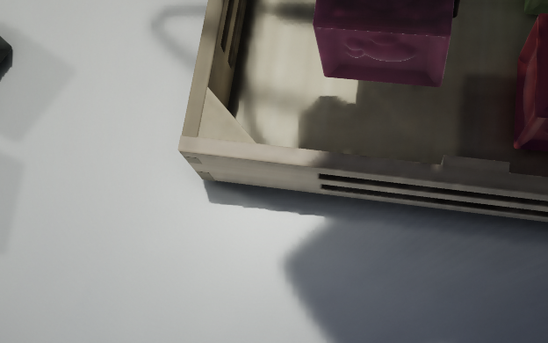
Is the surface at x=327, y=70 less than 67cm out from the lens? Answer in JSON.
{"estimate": true}
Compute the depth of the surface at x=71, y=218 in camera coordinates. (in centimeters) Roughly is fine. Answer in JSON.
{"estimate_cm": 42}
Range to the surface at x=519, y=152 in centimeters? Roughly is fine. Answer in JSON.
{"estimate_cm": 39}
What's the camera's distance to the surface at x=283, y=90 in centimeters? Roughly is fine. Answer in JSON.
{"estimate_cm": 41}
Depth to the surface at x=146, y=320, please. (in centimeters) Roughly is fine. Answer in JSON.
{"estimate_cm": 40}
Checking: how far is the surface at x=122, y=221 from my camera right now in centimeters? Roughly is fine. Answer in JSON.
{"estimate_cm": 41}
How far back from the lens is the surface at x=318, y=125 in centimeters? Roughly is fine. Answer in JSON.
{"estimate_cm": 41}
